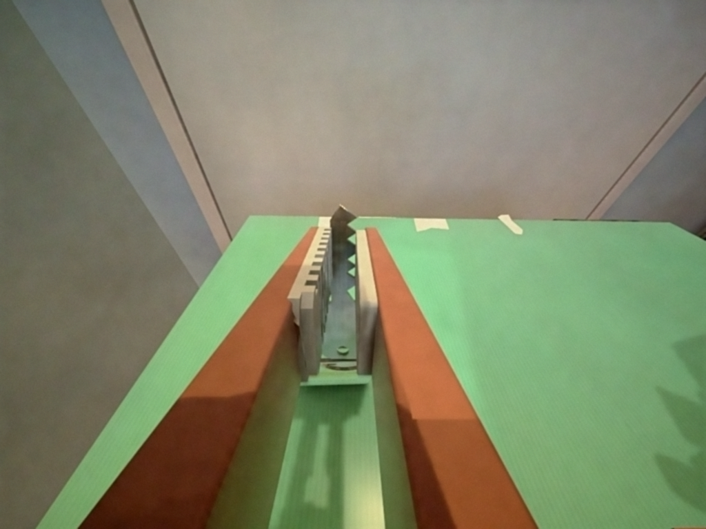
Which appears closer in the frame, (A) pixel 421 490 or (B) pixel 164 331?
(A) pixel 421 490

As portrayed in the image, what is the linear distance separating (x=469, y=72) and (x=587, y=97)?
252mm

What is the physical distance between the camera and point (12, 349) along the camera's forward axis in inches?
11.89

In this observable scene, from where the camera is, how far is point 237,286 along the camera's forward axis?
0.25 metres

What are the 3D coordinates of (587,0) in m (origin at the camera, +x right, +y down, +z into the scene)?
(0.361, -0.408, 0.356)

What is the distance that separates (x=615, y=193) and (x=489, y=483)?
90.1cm

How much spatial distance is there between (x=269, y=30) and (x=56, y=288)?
20.10 inches

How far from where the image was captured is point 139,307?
499mm

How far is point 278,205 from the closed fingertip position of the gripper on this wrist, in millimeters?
517

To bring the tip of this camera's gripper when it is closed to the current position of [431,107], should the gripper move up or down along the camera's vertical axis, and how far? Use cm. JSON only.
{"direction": "up", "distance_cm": 29.4}

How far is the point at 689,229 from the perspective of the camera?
0.72m

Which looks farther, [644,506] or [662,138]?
[662,138]

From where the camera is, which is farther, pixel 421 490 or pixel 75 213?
pixel 75 213

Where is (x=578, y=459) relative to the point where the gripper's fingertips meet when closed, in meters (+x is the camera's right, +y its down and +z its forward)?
(0.144, 0.125, 0.065)

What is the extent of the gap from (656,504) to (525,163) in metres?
0.58

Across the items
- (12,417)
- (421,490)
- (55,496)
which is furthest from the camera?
(55,496)

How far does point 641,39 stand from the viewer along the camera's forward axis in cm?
39.3

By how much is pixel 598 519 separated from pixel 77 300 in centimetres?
64.5

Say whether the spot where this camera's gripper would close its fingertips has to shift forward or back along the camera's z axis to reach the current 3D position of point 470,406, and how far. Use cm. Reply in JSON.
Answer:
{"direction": "back", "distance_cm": 5.6}

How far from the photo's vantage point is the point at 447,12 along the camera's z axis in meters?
0.35

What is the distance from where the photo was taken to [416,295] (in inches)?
9.55

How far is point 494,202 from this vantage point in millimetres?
588

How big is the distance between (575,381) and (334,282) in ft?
0.72

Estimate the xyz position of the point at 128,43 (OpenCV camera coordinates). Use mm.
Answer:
(-334, -329, 343)

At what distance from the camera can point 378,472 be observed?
0.452 ft

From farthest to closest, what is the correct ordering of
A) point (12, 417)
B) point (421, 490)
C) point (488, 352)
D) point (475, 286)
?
point (12, 417)
point (475, 286)
point (488, 352)
point (421, 490)

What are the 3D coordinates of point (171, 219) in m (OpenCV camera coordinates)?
(-0.437, -0.109, 0.555)
